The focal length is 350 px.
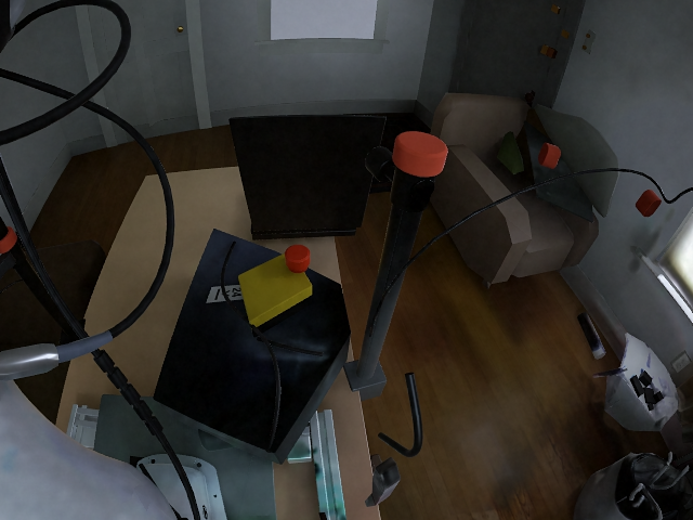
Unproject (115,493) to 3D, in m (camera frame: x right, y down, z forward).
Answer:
(-0.125, 0.126, 0.130)

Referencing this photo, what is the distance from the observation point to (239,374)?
459mm

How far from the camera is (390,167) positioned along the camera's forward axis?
349mm

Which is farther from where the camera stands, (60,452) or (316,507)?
(316,507)

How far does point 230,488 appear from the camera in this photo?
1.393 ft

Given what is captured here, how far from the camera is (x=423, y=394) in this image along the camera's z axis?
4.402ft

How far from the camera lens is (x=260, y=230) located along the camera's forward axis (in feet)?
2.680

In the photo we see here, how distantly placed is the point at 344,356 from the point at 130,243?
0.668 metres

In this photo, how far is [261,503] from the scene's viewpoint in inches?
16.30

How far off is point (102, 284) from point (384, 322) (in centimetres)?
69.7

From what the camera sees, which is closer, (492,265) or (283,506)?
(283,506)

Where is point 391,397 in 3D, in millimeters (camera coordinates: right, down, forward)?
(182, 554, 1329)

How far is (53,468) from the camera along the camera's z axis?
11.4 centimetres

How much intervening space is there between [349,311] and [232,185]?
0.839 metres

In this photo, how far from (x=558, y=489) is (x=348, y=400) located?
1.193 m

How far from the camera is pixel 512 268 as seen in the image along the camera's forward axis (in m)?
1.580

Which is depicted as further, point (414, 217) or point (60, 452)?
point (414, 217)
